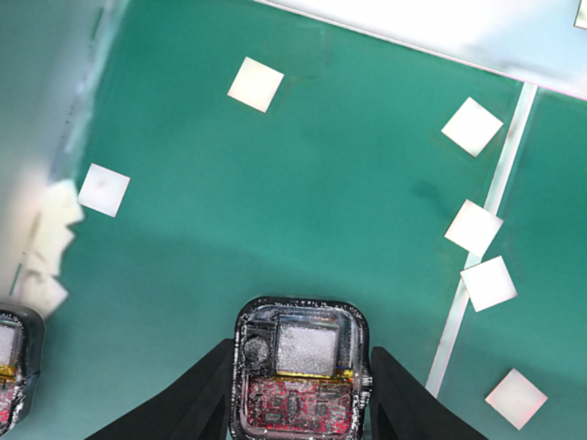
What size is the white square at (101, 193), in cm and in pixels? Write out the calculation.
Real size: about 1.5 cm
Edges: (95, 210), (111, 170)
Size in the image = sqrt((111 - 95)^2 + (210 - 170)^2) = 43 px
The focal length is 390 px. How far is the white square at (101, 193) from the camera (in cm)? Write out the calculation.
Distance from the camera = focal length * real size / size in the image = 390 * 1.5 / 43 = 13.6 cm
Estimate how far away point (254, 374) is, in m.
0.11
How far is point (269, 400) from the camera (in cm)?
11.3
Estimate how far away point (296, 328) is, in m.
0.11
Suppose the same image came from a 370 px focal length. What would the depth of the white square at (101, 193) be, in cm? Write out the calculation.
Distance from the camera = focal length * real size / size in the image = 370 * 1.5 / 43 = 12.9 cm
